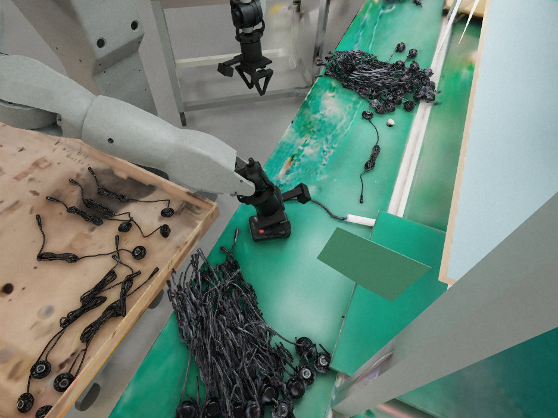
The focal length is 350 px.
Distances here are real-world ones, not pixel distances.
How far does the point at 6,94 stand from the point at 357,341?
789mm

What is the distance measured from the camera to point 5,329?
0.894 meters

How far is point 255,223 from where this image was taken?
0.928 metres

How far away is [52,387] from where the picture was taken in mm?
824

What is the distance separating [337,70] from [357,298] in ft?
3.077

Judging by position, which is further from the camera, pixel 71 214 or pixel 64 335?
pixel 71 214

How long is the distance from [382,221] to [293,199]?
251mm

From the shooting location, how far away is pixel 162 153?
0.668 meters

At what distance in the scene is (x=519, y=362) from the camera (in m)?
0.745

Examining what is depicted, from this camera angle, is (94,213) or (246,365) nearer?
(246,365)

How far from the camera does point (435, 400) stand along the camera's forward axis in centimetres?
69.6

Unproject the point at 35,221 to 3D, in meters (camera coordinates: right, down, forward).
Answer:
(-0.729, 0.038, 1.073)

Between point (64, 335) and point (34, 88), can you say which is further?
point (64, 335)

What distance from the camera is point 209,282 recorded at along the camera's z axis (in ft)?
2.722

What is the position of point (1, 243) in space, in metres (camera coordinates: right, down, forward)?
(-0.792, 0.100, 1.025)

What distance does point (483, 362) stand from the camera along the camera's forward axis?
0.740 meters

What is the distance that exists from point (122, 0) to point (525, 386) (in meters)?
1.339
